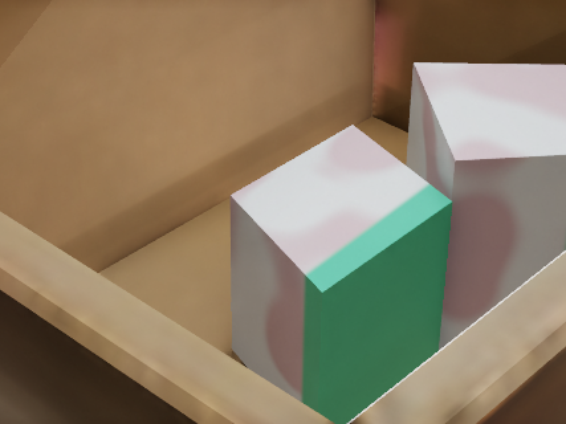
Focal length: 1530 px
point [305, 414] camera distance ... 8.3 in.
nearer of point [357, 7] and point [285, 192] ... Point [285, 192].
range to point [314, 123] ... 28.6 in.
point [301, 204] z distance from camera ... 22.3 in.
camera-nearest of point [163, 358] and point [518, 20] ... Point [163, 358].
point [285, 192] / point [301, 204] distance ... 0.4 in.
